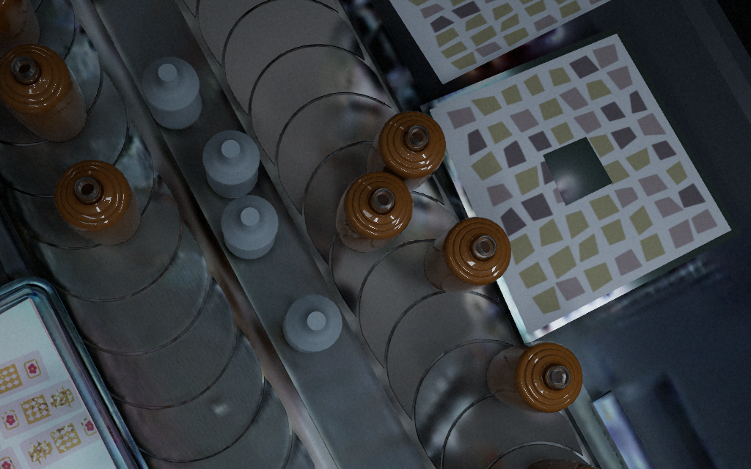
Would you mind estimating how wide the white bottle located at (x=248, y=237) is (mm)? Write numbers in words. Sixty-eight millimetres
What gripper opening do I need for the orange-brown bottle located at (x=535, y=384) (mm)? Write numbers in words. Eighty-five millimetres
From where this photo was taken, how far away is the white bottle located at (x=248, y=237) (mm)? Write numbers in words. One thousand fifty-two millimetres
